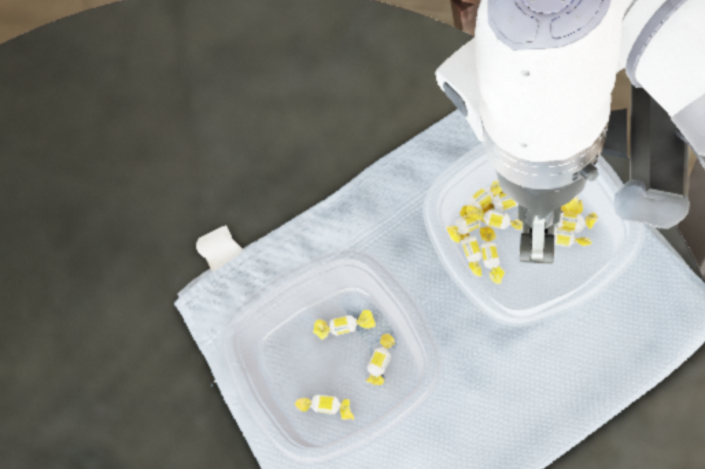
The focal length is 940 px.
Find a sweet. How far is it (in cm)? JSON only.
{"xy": [368, 322], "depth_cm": 88.2}
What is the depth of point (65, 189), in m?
0.99
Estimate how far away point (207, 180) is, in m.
0.98
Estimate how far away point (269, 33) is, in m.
1.03
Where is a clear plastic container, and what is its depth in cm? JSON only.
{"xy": [270, 386], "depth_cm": 87.9}
